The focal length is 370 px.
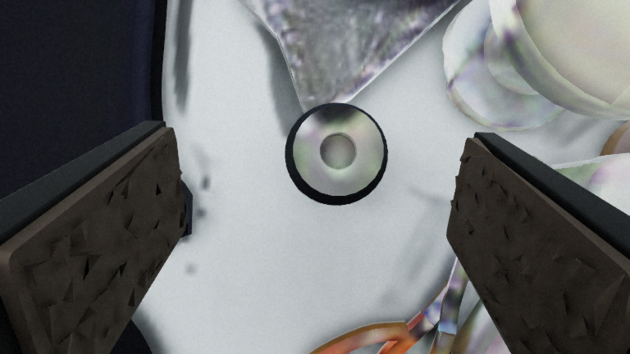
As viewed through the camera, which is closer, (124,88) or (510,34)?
(510,34)

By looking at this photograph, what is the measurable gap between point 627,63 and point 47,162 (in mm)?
243

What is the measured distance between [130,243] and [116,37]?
0.17m

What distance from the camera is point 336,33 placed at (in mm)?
184

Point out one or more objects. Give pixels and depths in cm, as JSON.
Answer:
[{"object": "orange handled scissors", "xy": [447, 301], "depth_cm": 20.0}, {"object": "slim black cylinder", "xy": [332, 170], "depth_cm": 11.2}]

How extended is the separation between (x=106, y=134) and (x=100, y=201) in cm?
16.0

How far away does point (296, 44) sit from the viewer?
0.19 meters

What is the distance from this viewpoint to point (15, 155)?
18.5 centimetres

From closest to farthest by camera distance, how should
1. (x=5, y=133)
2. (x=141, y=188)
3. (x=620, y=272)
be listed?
(x=620, y=272) < (x=141, y=188) < (x=5, y=133)

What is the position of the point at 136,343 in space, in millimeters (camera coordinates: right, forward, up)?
(-95, 197, -89)

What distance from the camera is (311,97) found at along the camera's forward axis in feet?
0.63

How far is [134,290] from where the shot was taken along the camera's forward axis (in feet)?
0.20

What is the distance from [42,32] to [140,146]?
0.577 feet

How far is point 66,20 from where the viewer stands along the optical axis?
7.38 inches

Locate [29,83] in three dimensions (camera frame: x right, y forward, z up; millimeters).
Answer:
(-144, 186, 47)

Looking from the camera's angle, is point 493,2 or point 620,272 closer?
point 620,272

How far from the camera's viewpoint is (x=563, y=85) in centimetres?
12.4

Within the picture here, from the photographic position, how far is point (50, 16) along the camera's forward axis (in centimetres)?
18.7
